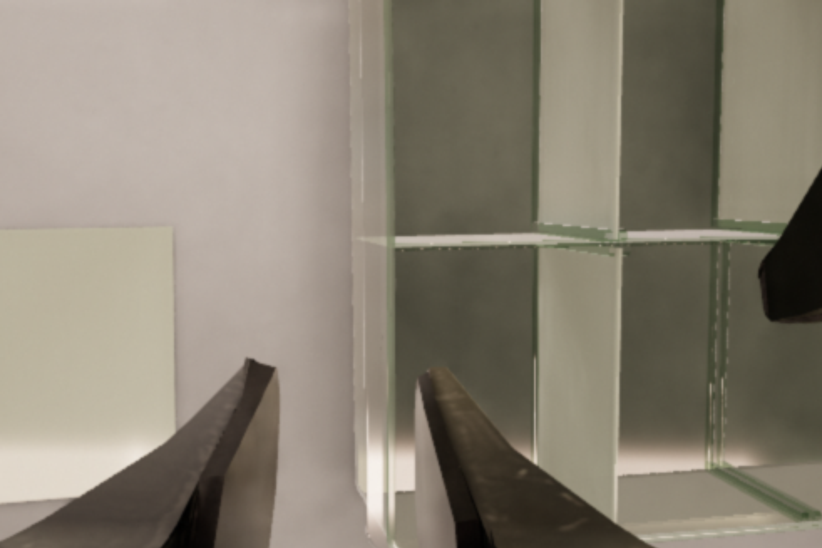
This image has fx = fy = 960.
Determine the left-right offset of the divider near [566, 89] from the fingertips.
48 mm to the right.
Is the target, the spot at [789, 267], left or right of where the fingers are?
Right.
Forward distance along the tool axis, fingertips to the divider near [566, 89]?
89 mm.
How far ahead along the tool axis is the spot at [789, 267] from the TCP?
37 mm.
